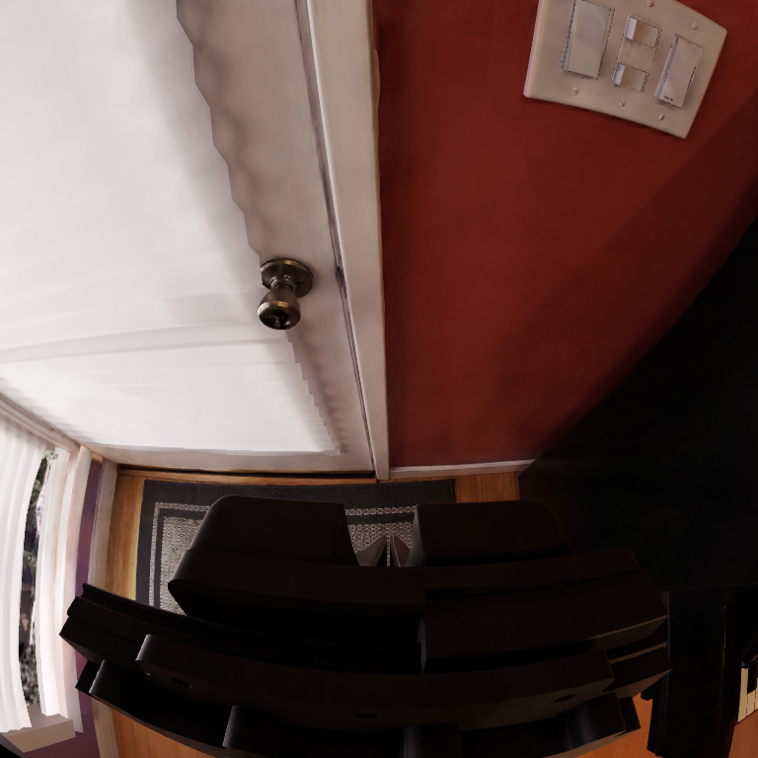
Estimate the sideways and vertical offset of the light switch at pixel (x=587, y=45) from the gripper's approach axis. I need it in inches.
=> 5.5 in to the right, 10.8 in up.
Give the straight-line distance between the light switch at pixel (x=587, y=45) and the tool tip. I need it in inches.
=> About 13.5 in.
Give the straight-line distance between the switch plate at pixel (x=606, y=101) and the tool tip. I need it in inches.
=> About 13.6 in.
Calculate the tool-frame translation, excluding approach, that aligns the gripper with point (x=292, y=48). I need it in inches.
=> 2.9 in to the left, 10.2 in up.
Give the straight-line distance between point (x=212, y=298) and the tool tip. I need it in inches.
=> About 14.7 in.
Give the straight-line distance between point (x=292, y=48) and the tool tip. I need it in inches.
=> About 12.4 in.
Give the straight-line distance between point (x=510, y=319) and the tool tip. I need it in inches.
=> About 15.8 in.
